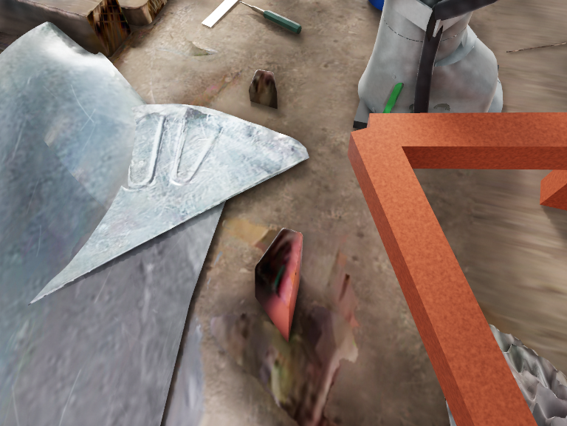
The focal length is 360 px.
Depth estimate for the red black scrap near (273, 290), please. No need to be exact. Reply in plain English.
Roughly 45 cm.
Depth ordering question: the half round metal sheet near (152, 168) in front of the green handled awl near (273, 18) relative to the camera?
Yes
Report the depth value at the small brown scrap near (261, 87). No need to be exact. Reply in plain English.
61 cm.
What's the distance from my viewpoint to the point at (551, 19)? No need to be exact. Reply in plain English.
65 cm, roughly.
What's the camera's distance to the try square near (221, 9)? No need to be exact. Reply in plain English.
Around 73 cm.
